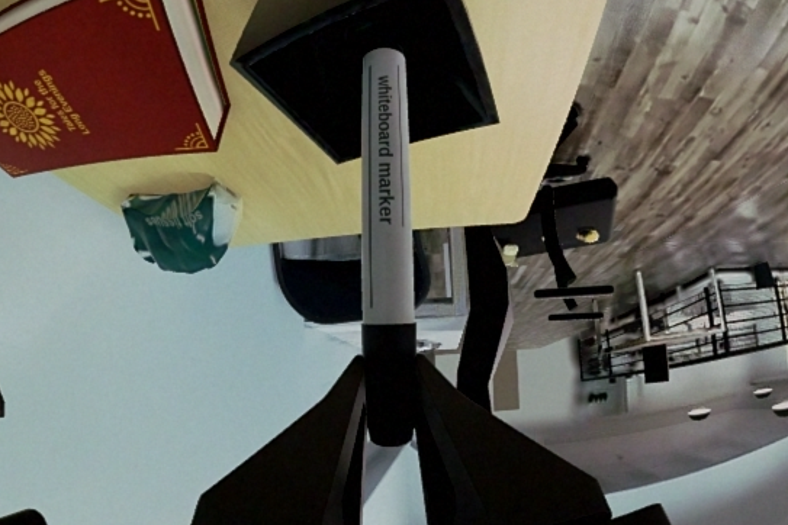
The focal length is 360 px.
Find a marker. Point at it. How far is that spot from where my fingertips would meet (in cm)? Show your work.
Where the fingertips would meet: pixel (389, 368), depth ≈ 11.6 cm
Marker: pixel (395, 329), depth ≈ 10.3 cm
Ahead = object depth - fingertip depth = 10.3 - 11.6 = -1.3 cm
Right of the fingertips ≈ 0.2 cm
Down from the fingertips ≈ -1.5 cm
Straight-line distance = √(ahead² + right² + down²) = √((-1.3)² + 0.2² + (-1.5)²) = 2.0 cm
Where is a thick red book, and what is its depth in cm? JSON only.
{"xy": [102, 52], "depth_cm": 13.9}
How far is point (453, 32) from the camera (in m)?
0.176
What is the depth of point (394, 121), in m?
0.109
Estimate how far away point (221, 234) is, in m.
0.420
